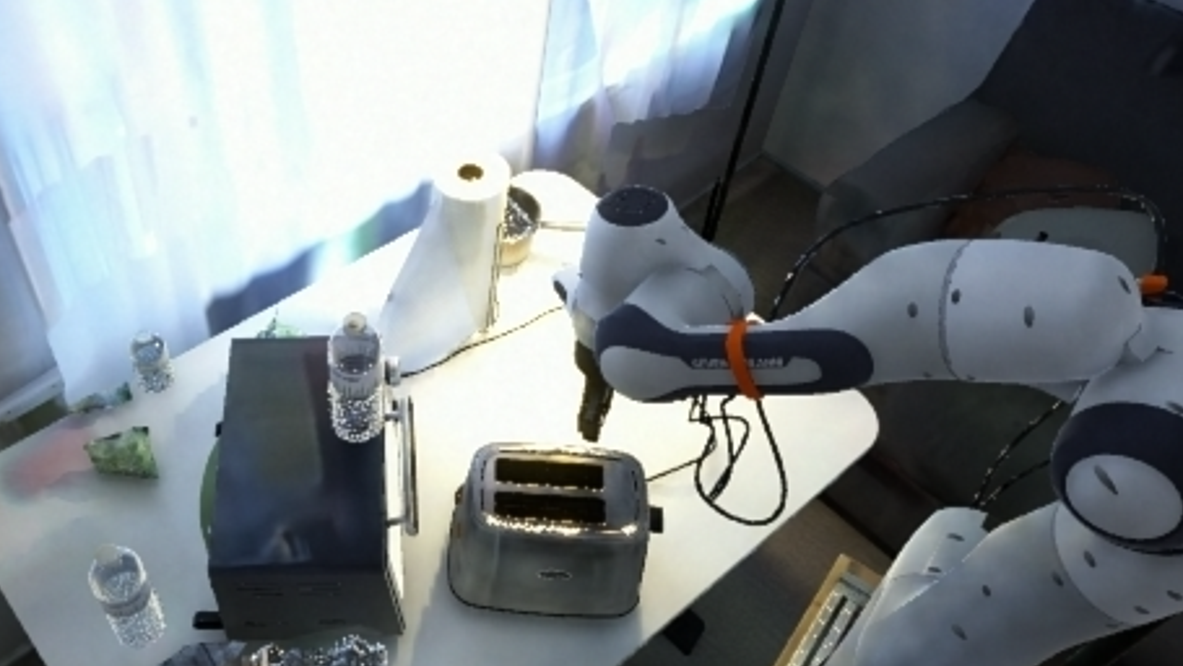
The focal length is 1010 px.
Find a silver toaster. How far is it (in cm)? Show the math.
Position in the image: (549, 563)
Edge pixels: (548, 616), (563, 445)
Apparent size = sqrt((563 - 548)^2 + (616 - 445)^2) = 172 px
Physical size ≈ 22.5 cm
Distance from the camera = focal length * physical size / apparent size = 1010 * 22.5 / 172 = 132.1 cm
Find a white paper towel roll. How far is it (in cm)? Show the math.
Position in the image: (461, 243)
Edge pixels: (416, 371), (494, 153)
Apparent size = sqrt((494 - 416)^2 + (371 - 153)^2) = 232 px
Physical size ≈ 35.8 cm
Distance from the camera = focal length * physical size / apparent size = 1010 * 35.8 / 232 = 155.9 cm
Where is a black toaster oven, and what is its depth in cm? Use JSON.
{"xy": [313, 550], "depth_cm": 116.1}
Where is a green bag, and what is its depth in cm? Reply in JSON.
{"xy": [141, 461], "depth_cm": 142.3}
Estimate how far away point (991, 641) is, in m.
0.86
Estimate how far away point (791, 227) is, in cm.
296.3
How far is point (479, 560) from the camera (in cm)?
124.7
